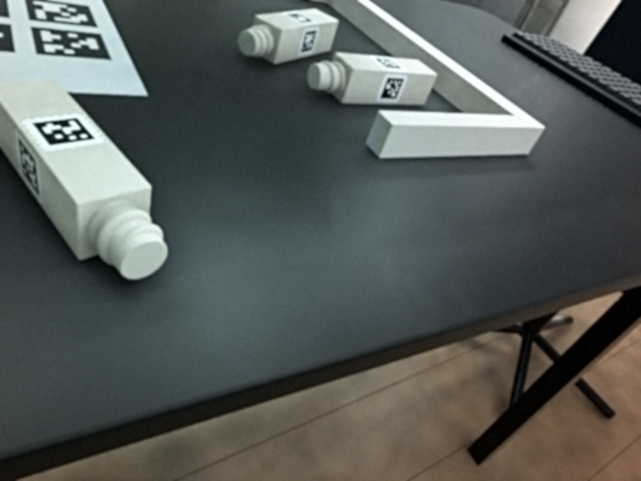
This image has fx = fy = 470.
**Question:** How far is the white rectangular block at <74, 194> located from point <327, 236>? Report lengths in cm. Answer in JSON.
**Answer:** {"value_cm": 12.8}

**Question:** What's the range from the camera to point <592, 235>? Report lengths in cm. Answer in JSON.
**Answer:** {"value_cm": 35.7}

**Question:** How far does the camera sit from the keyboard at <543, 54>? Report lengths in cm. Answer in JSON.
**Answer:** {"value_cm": 74.3}

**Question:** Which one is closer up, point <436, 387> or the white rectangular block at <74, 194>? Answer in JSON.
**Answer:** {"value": "white rectangular block at <74, 194>"}

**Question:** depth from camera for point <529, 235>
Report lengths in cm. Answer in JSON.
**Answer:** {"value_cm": 33.0}

